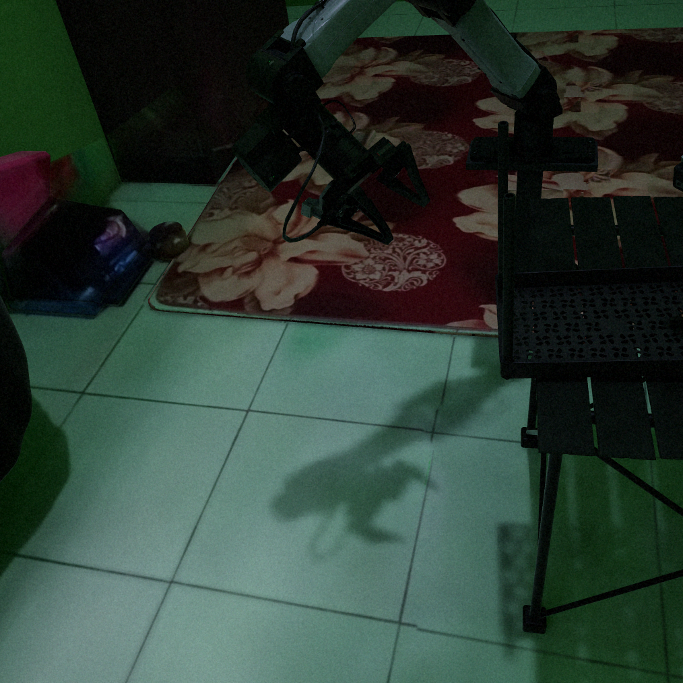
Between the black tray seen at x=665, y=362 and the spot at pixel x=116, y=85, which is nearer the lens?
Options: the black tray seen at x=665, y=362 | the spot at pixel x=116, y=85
the black tray seen at x=665, y=362
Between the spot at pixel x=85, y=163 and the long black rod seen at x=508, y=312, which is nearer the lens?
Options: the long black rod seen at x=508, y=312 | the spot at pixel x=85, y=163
the long black rod seen at x=508, y=312
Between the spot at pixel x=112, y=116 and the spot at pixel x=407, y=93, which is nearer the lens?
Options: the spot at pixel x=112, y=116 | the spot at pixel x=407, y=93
the spot at pixel x=112, y=116
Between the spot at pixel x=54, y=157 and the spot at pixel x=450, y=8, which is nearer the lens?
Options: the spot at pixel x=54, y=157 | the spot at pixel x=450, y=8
the spot at pixel x=450, y=8
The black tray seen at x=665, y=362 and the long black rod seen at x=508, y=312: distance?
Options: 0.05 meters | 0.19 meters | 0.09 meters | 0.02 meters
0.19 meters
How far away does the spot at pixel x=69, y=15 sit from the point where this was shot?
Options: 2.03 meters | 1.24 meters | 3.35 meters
2.03 meters
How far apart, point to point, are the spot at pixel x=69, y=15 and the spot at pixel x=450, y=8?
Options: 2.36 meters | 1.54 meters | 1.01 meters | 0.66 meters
1.54 meters
